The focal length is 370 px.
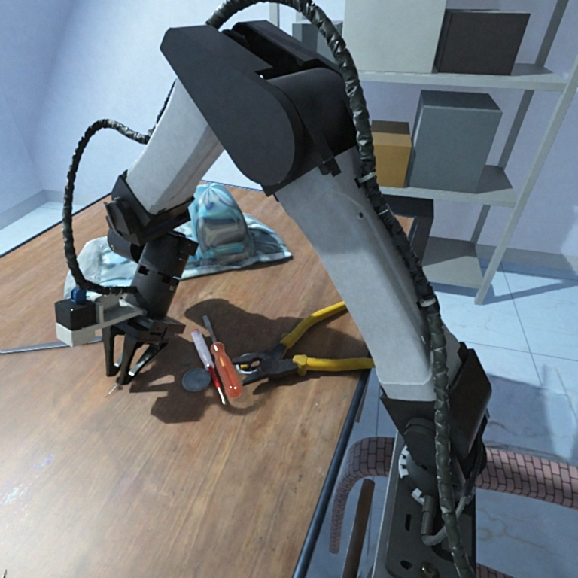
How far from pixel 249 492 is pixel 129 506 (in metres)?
0.12

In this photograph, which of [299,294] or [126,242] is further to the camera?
[299,294]

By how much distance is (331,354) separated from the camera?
0.54m

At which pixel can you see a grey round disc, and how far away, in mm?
(199,375), 511 mm

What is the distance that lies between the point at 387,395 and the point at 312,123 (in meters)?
0.22

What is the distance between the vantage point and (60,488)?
39.7cm

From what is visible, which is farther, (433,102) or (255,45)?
(433,102)

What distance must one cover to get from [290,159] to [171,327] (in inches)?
12.29

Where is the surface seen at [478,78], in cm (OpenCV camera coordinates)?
(64.2, -71.3, 126.3)

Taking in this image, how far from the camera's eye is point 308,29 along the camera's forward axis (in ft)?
4.54

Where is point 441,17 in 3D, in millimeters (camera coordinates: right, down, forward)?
(499, -889, 1221)

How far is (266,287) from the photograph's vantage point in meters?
0.66

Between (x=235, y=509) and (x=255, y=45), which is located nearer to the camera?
(x=255, y=45)

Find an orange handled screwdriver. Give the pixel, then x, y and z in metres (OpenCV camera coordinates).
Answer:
[231, 382], at (-0.074, 0.121, 0.481)

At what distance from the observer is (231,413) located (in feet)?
1.53

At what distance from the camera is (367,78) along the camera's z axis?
1341mm

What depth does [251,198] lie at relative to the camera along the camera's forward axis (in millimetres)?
939

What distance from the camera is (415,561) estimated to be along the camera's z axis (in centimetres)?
32.4

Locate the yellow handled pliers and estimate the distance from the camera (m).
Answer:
(276, 370), 0.493 m
